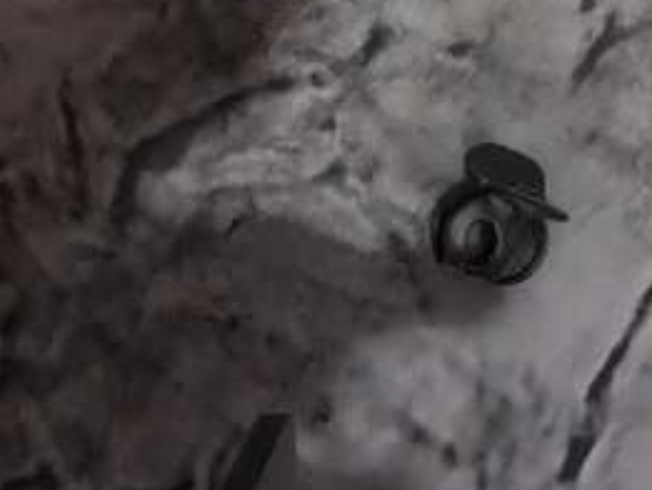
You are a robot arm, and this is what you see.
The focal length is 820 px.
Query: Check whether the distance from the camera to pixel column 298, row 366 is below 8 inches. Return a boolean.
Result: false
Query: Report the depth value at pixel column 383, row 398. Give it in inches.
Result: 14.4
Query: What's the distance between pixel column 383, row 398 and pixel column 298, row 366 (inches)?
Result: 1.6
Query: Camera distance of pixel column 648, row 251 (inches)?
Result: 13.5
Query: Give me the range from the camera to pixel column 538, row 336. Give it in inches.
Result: 14.0
